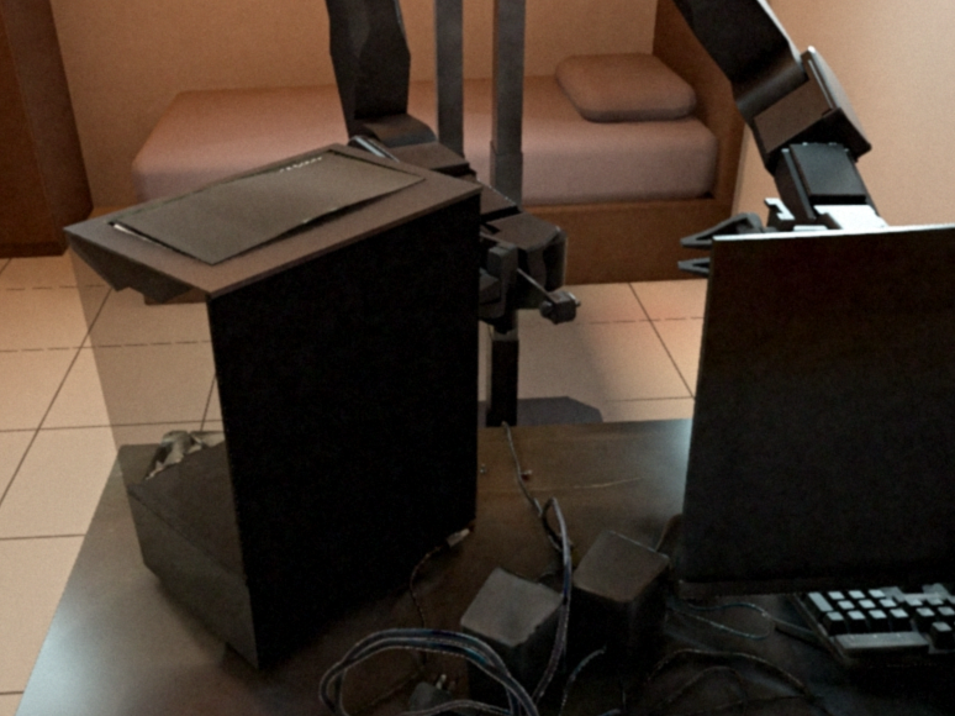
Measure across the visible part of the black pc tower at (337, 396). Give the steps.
True size ≈ 35.0 cm
Edges: (116, 450), (478, 362)
Apparent size = √((478 - 116)² + (450 - 362)²) = 373 px
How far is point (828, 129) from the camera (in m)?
1.09
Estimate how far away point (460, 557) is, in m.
0.99
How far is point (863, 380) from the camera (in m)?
0.70
